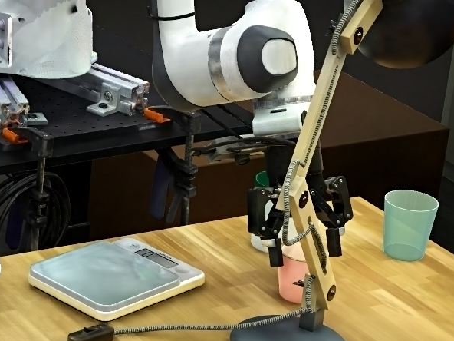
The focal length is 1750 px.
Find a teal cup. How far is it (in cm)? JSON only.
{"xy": [406, 215], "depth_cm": 243.5}
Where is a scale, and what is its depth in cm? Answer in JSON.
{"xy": [93, 271], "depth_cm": 229.7}
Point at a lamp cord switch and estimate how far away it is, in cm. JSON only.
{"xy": [91, 337], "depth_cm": 214.8}
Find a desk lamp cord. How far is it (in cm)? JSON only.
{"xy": [299, 238], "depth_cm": 207.0}
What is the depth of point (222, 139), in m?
2.337
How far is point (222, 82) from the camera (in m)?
2.209
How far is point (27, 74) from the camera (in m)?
2.633
